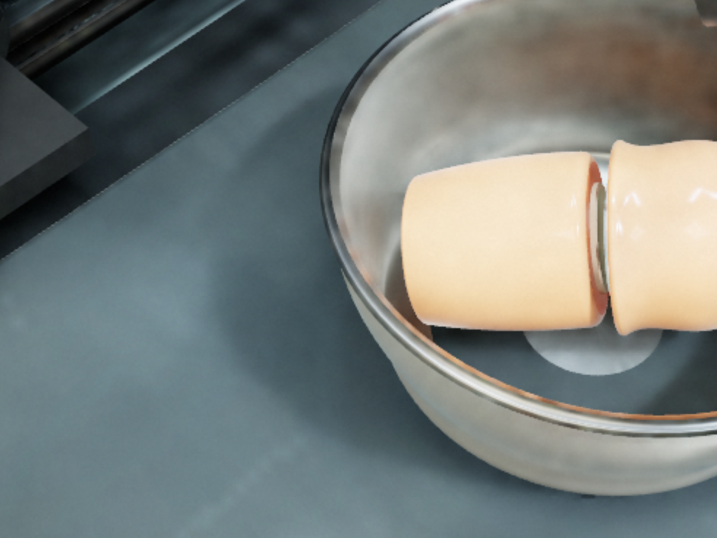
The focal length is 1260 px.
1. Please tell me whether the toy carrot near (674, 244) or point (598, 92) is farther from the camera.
Point (598, 92) is the farther one.
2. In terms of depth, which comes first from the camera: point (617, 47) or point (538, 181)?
The closer one is point (538, 181).
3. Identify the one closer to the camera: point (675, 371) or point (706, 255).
Point (706, 255).
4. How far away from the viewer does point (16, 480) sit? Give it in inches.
The depth is 10.3 in.
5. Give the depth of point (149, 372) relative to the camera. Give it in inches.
10.9 in, roughly.
